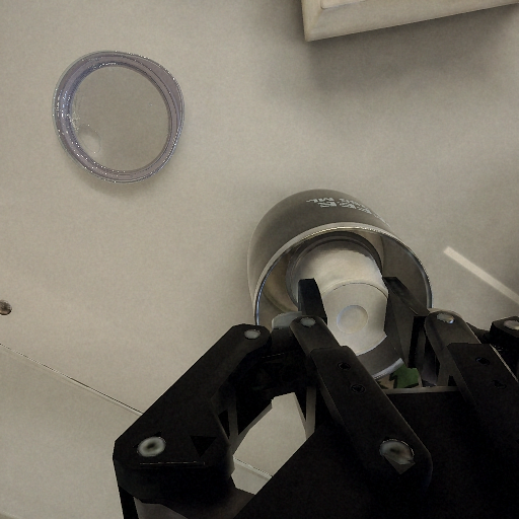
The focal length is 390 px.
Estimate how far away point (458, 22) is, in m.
0.24
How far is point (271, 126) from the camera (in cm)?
25.6
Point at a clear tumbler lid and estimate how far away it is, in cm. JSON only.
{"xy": [98, 89], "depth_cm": 24.1}
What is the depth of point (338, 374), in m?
0.09
